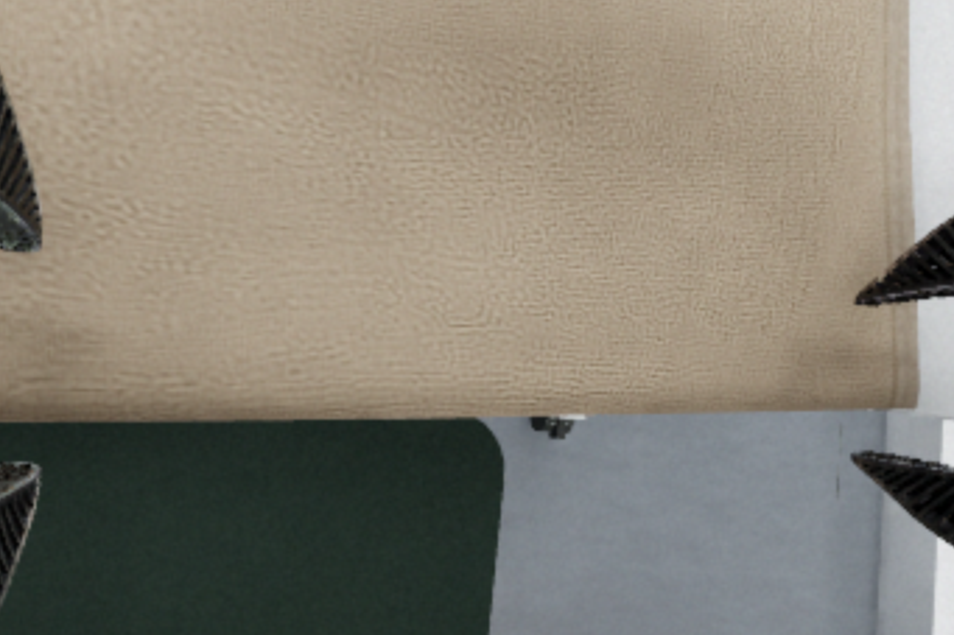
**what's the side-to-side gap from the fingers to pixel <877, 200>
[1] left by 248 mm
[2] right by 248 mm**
[2] right by 248 mm

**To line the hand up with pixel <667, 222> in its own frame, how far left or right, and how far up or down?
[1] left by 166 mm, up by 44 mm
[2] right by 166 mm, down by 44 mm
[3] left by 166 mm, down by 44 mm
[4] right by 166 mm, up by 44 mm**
[4] right by 166 mm, up by 44 mm

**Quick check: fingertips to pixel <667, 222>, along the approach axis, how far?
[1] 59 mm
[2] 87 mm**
[2] 87 mm

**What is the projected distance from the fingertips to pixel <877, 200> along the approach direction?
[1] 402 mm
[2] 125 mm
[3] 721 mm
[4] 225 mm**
[2] 125 mm

